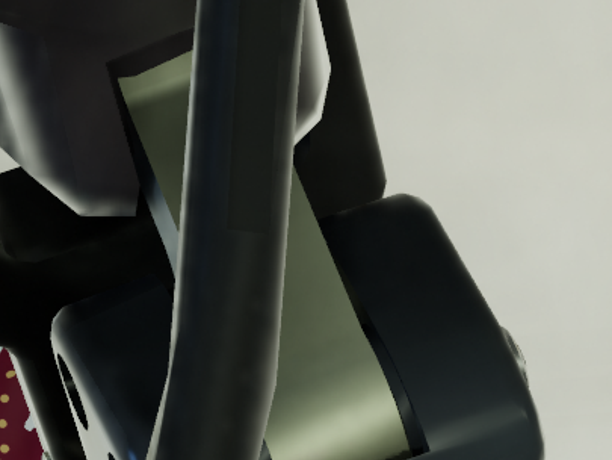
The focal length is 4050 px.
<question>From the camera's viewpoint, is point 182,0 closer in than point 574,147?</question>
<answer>yes</answer>
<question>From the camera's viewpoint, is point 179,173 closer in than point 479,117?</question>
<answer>yes</answer>
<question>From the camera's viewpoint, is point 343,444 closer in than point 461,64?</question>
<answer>yes</answer>
